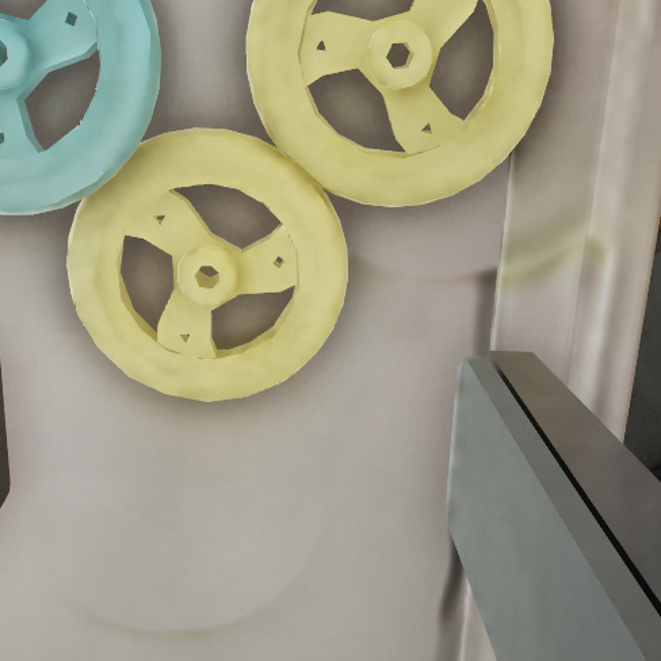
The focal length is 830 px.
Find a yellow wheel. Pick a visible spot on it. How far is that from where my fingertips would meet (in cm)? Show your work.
Where the fingertips would meet: pixel (230, 425), depth ~ 7.5 cm
Yellow wheel: pixel (264, 358), depth ~ 9.3 cm
Ahead = object depth - fingertip depth = 9.3 - 7.5 = 1.8 cm
Right of the fingertips ~ 0.2 cm
Down from the fingertips ~ -0.5 cm
Total distance = sqrt(ahead**2 + right**2 + down**2) = sqrt(1.8**2 + 0.2**2 + (-0.5)**2) = 1.9 cm
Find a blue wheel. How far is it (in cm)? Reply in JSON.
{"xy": [111, 125], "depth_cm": 7.9}
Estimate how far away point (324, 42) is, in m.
0.08
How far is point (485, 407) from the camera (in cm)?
6.4
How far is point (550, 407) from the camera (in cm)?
6.3
